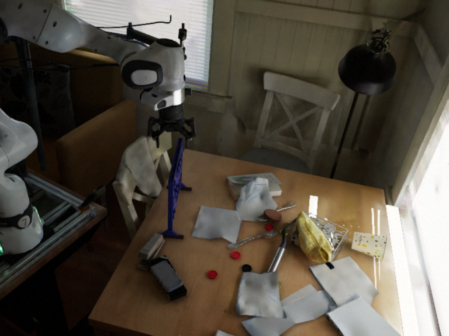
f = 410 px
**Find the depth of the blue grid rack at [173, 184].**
1.3 m

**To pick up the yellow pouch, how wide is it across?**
0.1 m

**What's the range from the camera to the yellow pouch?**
1.4 m

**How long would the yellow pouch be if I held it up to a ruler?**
0.2 m

